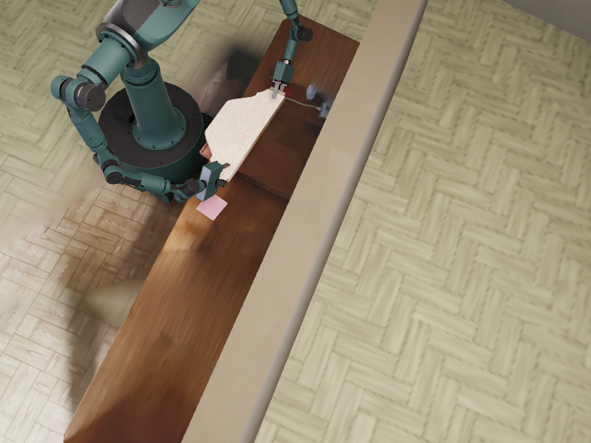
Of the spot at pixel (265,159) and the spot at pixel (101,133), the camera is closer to the spot at pixel (101,133).
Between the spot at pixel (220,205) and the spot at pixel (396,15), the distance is 1.0 meters.
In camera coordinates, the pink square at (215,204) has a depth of 2.2 meters.
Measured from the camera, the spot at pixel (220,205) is 2.2 meters away.
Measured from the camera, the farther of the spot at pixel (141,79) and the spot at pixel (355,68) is the spot at pixel (141,79).
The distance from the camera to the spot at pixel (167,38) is 1.6 meters.
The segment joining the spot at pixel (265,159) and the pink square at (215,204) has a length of 0.3 meters.
